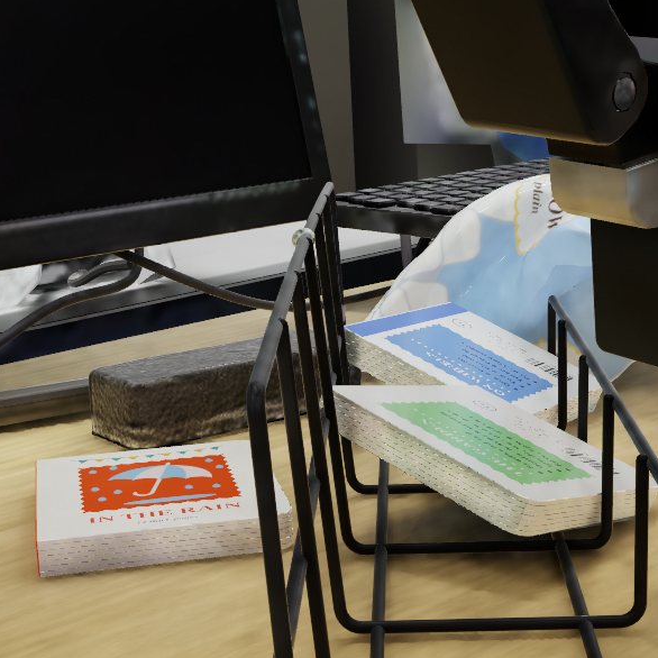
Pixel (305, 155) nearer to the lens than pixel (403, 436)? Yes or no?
no

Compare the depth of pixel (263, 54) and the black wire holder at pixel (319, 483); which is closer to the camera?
the black wire holder at pixel (319, 483)

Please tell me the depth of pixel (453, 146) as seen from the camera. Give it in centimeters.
215.5 cm

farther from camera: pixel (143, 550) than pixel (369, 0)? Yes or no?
no

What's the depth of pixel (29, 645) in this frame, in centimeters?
45.0 cm

